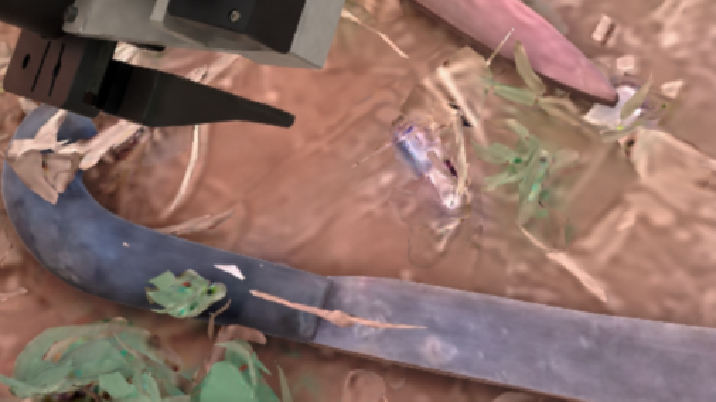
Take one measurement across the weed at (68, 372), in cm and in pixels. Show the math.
True size ≈ 4.8 cm
Edges: (1, 383), (124, 363)
Apparent size = √((124 − 1)² + (383 − 363)²) = 125 px
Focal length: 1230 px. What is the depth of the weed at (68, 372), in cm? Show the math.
Depth = focal length × true size / apparent size = 1230 × 4.8 / 125 = 47.2 cm
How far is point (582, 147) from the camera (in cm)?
56.7
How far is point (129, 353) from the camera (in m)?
0.528
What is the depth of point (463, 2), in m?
0.597
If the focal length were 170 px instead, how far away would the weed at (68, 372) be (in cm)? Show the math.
Depth = focal length × true size / apparent size = 170 × 4.8 / 125 = 6.5 cm
